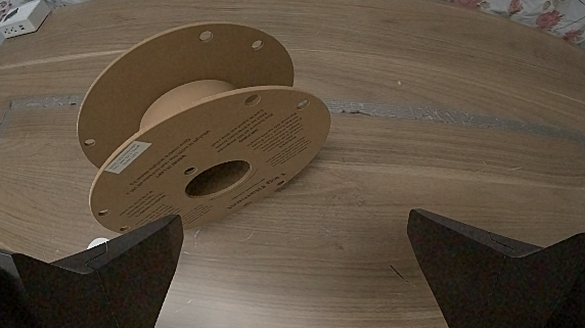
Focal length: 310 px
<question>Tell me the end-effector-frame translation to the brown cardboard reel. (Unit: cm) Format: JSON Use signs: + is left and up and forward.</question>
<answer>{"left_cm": 4.7, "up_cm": 3.6, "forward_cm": 5.2}</answer>
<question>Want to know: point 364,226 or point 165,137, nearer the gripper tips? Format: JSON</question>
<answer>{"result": "point 165,137"}</answer>
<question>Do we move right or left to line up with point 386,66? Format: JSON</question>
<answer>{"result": "right"}</answer>
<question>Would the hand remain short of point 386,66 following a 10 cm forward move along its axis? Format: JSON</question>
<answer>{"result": true}</answer>
